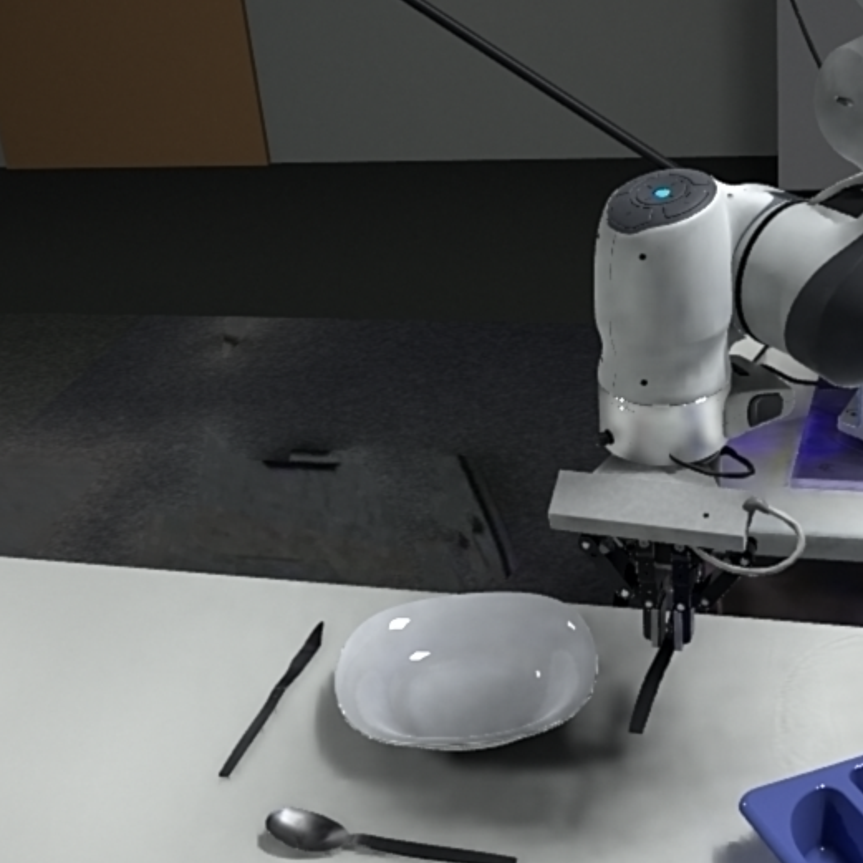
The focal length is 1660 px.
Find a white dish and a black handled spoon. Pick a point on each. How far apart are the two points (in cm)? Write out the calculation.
White dish: pixel (476, 696), depth ≈ 134.8 cm
Black handled spoon: pixel (285, 824), depth ≈ 123.0 cm
Offset in the image plane ≈ 16.8 cm
Depth offset = 134.8 - 123.0 = 11.8 cm
Distance = √(offset in the image plane² + depth offset²) = √(16.8² + 11.8²) = 20.5 cm
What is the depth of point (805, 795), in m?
1.13
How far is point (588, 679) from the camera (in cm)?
128.9
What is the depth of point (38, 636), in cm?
151.7
